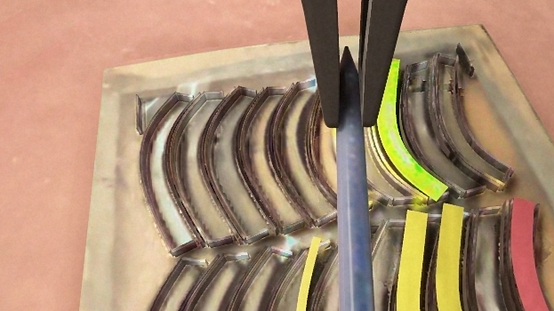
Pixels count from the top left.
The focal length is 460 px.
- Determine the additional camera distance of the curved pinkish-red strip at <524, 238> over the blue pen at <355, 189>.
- 3.1 inches
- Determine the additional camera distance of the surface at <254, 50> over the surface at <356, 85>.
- 5.8 inches
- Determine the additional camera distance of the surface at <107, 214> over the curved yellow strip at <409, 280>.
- 1.6 inches
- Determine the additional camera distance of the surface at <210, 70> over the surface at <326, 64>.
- 6.3 inches
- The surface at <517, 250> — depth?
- 7.2 inches
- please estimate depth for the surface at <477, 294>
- 7.2 inches
